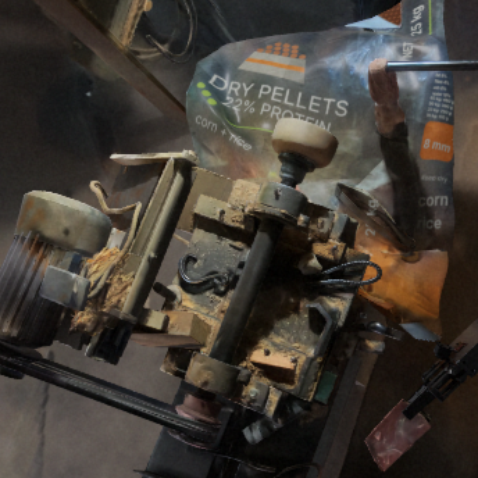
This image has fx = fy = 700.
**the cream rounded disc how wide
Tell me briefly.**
0.2 ft wide.

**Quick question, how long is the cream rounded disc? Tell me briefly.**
Roughly 0.4 ft at its longest.

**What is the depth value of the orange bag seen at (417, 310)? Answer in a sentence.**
I'd say 5.3 ft.

